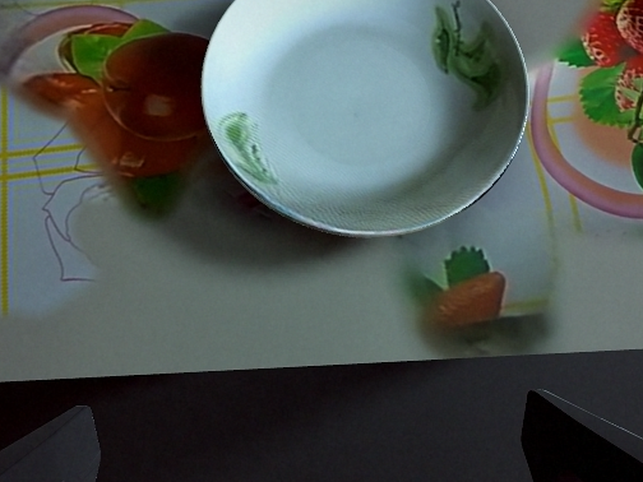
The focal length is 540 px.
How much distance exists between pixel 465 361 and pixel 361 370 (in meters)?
0.200

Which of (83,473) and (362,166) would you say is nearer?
(83,473)

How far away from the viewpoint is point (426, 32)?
0.297m

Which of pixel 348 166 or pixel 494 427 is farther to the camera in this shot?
pixel 494 427

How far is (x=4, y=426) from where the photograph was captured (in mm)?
991

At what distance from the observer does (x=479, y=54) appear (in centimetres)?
28.7

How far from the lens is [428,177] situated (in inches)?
10.73

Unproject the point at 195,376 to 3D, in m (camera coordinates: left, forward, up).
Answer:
(0.240, 1.027, -0.259)

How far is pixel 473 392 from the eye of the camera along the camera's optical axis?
1.040 m

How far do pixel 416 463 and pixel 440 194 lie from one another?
2.835ft

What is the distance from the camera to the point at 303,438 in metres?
1.007

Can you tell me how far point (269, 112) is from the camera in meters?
0.283

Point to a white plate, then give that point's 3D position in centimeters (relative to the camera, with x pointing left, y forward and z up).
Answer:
(394, 38), at (-4.1, 30.0, 11.3)

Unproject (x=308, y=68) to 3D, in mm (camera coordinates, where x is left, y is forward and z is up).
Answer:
(7, 295, 95)

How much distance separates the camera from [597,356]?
1.067 meters

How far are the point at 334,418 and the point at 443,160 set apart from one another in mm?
831

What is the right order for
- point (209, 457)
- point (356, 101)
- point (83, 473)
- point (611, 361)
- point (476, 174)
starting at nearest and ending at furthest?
point (83, 473)
point (476, 174)
point (356, 101)
point (209, 457)
point (611, 361)

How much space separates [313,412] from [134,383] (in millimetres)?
344
